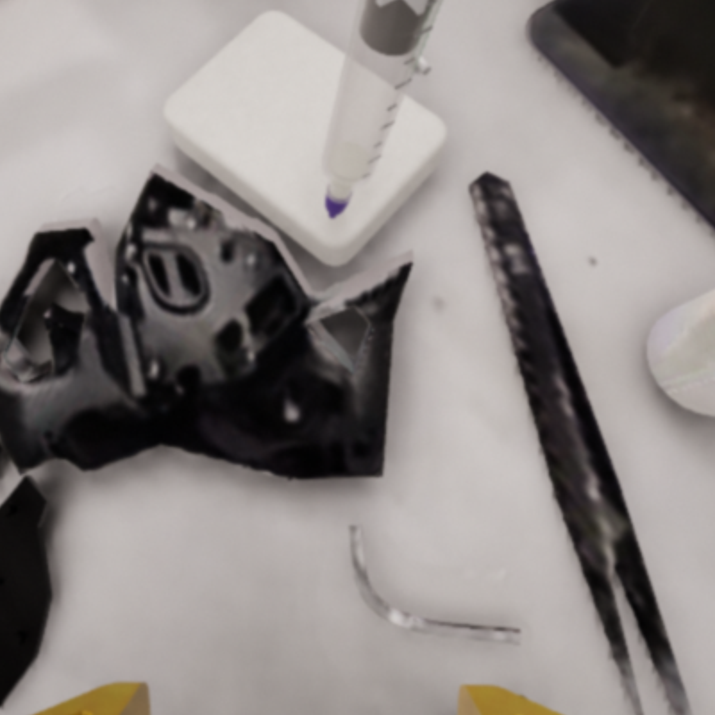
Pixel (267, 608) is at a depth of 0.127 metres.
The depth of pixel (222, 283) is 0.118 metres.
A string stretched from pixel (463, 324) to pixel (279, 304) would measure 0.051 metres.
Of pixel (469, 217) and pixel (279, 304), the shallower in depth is pixel (279, 304).
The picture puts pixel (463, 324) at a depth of 0.143 metres.
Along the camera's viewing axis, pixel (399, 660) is 0.126 metres out.
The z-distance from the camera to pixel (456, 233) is 0.148 metres.
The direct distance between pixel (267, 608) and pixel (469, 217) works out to 0.111 metres.
